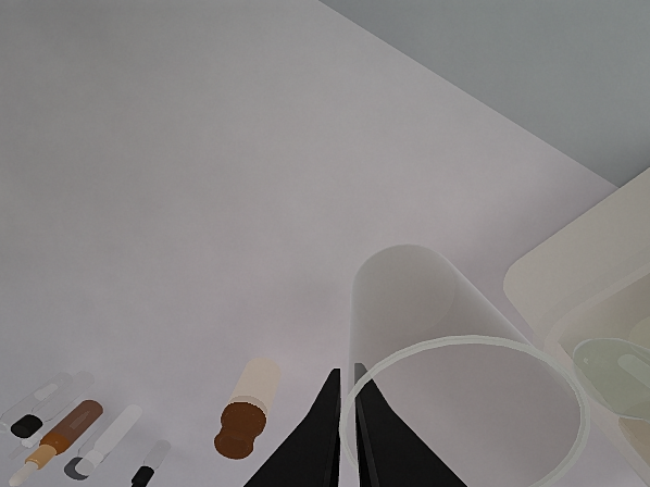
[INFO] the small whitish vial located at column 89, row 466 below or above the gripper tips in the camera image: Below
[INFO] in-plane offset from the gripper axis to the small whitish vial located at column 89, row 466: Left: 26 cm / down: 21 cm
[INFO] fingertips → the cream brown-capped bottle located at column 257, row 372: 20 cm
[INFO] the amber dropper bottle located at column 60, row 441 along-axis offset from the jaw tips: 11 cm
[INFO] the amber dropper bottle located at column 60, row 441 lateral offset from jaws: Left: 31 cm
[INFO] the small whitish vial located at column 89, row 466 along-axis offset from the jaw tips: 9 cm
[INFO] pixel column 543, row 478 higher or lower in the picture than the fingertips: Lower
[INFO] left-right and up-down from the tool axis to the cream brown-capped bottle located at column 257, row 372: Left: 9 cm / down: 12 cm
